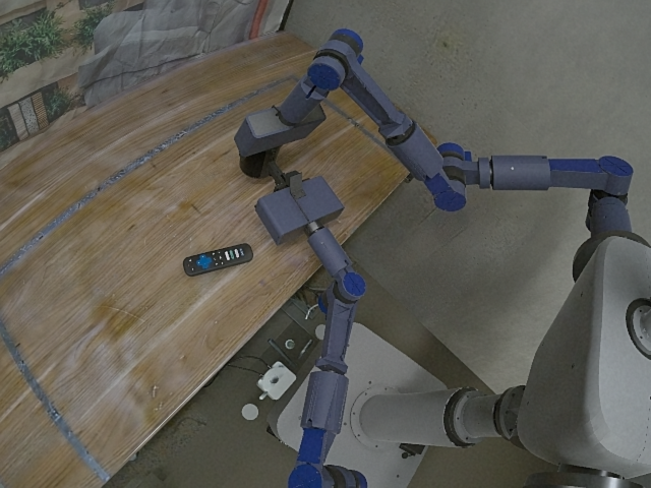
(1) What's the range from the camera to the black tv remote at (245, 256)?
Solution: Approximately 64 cm.
(2) Between the surface at (401, 34) and the surface at (272, 133), what's closest to the camera?
Solution: The surface at (272, 133) is the nearer one.
(3) distance camera the surface at (295, 220)
Solution: The depth is 59 cm.
(4) What depth would a depth sensor at the camera report for the surface at (417, 173)?
Solution: The camera is 55 cm from the surface at (417, 173).
(5) Estimate the true distance between the surface at (272, 133) and the black tv remote at (245, 256).
Solution: It comes to 25 cm.
